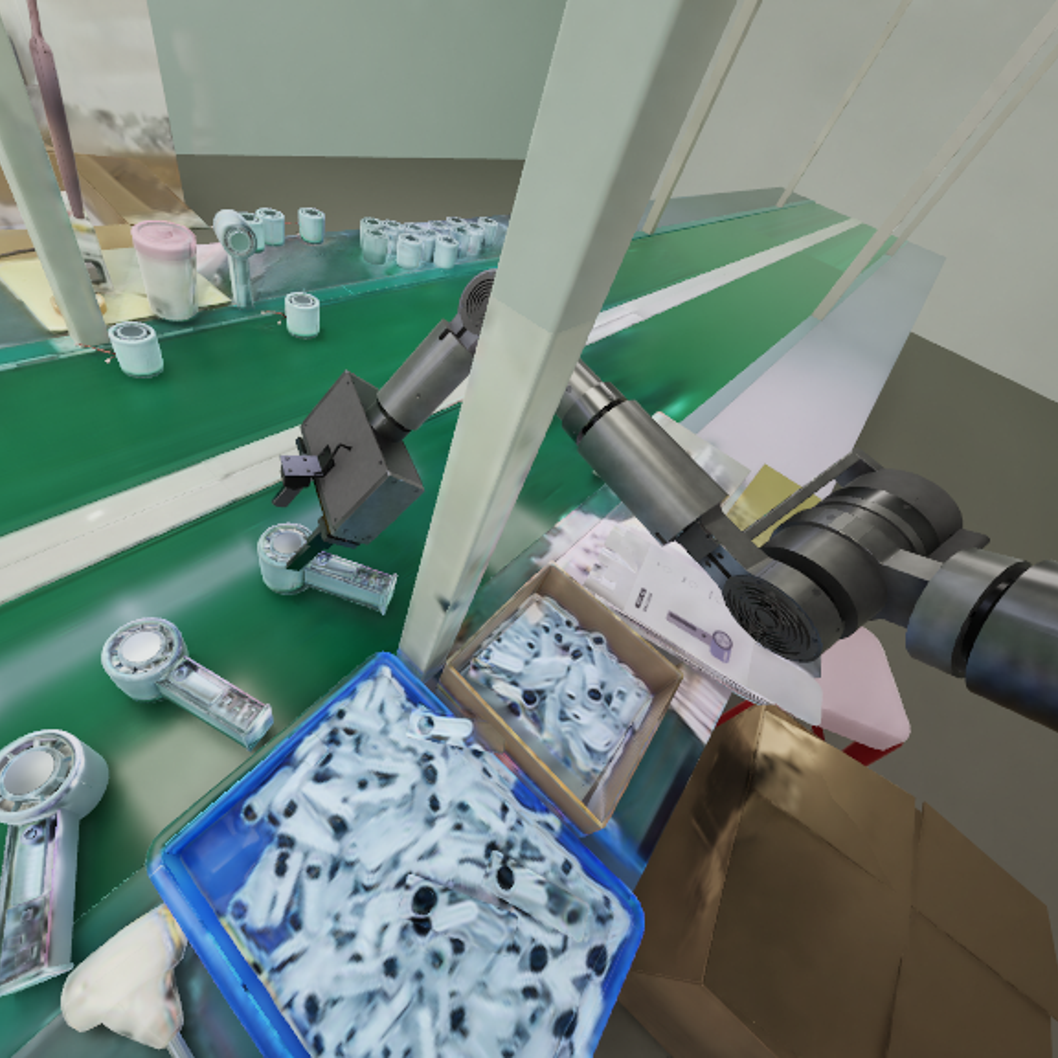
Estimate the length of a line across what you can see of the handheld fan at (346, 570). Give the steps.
Real size: about 14.7 cm
Edge pixels: (259, 553), (394, 580)
Apparent size = sqrt((394 - 259)^2 + (580 - 553)^2) = 138 px
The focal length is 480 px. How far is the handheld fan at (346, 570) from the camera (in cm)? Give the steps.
Depth = focal length * real size / apparent size = 480 * 14.7 / 138 = 51.1 cm
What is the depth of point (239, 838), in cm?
37.2
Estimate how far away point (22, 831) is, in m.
0.332
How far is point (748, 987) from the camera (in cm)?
59.3
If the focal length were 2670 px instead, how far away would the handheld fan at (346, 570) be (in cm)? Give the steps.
Depth = focal length * real size / apparent size = 2670 * 14.7 / 138 = 284.4 cm
